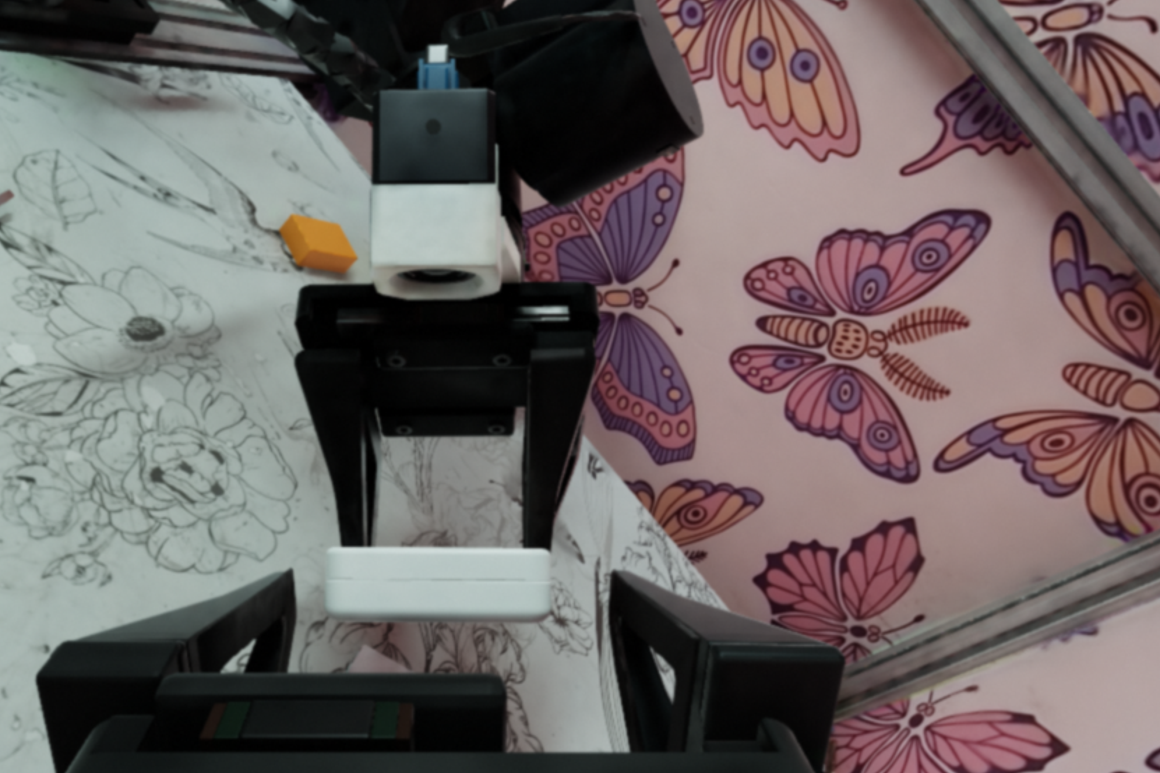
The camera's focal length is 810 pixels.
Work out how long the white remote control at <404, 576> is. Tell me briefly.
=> I make the white remote control at <404, 576> about 2.0 inches.
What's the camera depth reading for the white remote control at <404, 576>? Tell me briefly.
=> Depth: 7.0 inches.
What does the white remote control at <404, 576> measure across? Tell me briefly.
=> About 0.6 inches, judging by the image.
